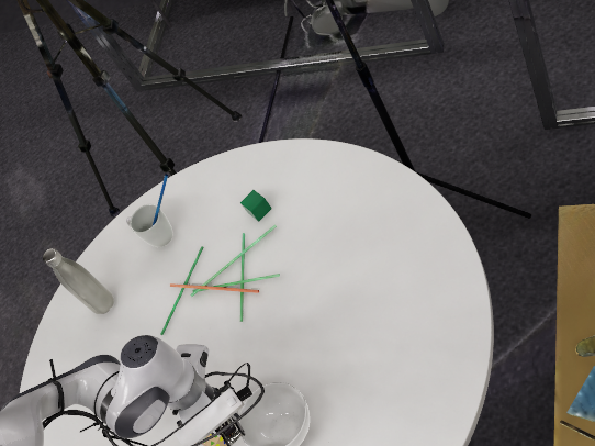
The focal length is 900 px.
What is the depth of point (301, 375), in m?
1.974
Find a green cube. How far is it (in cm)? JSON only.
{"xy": [254, 198], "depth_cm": 225.3}
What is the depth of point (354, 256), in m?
2.088
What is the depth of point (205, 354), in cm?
170.5
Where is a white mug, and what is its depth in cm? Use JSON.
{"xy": [145, 223], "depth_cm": 237.2}
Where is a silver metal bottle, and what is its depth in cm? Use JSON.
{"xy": [92, 288], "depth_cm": 224.4}
